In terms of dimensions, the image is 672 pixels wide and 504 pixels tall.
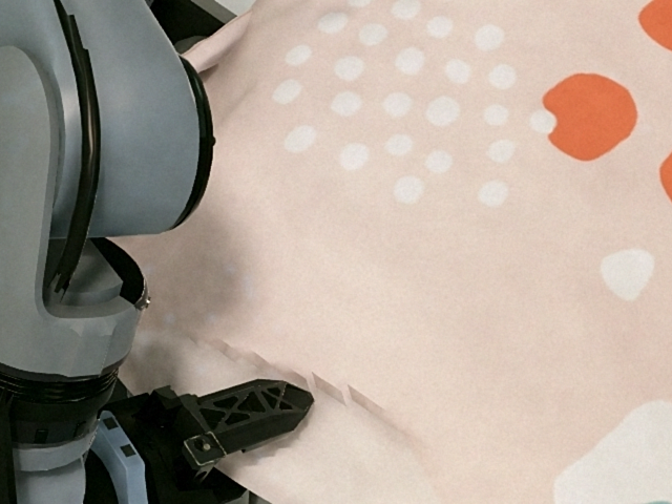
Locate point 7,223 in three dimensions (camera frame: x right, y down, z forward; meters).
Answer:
(-0.103, -0.009, 0.493)

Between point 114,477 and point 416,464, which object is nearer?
point 114,477

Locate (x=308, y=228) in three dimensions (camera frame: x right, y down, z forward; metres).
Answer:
(-0.013, -0.011, 0.729)

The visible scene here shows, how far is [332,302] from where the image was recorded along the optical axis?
722 millimetres

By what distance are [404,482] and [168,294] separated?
0.142 meters

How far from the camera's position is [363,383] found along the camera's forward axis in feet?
2.340

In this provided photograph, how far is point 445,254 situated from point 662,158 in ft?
0.387

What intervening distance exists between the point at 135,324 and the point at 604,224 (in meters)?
0.278

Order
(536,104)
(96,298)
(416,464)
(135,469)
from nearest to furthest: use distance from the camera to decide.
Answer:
1. (96,298)
2. (135,469)
3. (416,464)
4. (536,104)

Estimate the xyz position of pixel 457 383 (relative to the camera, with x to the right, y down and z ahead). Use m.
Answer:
(0.055, 0.060, 0.711)

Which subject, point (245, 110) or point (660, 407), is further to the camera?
point (245, 110)

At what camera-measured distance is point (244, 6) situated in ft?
5.061

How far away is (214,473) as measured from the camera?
2.359 ft

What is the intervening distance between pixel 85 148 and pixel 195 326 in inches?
10.03

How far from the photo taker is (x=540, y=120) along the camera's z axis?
74.9cm

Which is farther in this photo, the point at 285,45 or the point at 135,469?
the point at 285,45

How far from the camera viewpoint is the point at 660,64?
76.8cm

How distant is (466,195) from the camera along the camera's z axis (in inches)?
28.85

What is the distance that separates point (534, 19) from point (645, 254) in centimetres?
13.4

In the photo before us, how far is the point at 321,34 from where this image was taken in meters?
0.770

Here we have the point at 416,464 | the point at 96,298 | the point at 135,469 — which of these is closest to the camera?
the point at 96,298

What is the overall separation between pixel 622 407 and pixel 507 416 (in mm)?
52

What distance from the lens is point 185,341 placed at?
72.7cm
